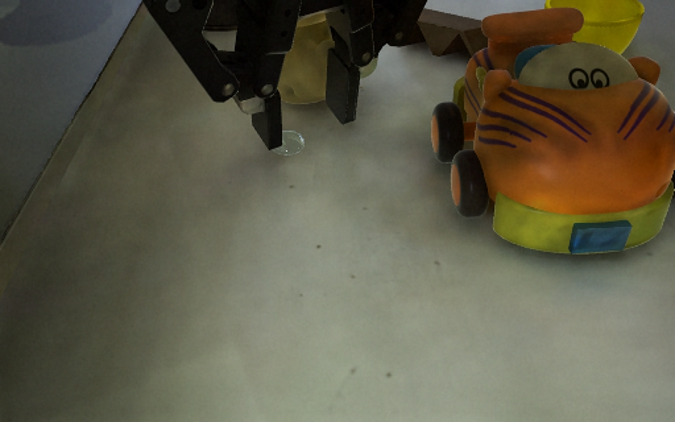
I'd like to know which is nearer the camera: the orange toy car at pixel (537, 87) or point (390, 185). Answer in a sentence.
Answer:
The orange toy car at pixel (537, 87) is the nearer one.
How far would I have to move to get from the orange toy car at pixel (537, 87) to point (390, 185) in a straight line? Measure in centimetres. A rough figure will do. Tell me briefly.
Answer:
Roughly 9 cm.
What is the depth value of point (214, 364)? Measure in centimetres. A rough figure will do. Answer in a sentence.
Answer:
I'd estimate 20 cm.
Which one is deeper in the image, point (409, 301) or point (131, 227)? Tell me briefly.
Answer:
Looks like point (131, 227).
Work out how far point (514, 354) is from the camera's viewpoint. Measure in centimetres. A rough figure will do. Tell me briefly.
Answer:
About 20 cm from the camera.
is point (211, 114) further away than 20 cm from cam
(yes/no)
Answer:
Yes.
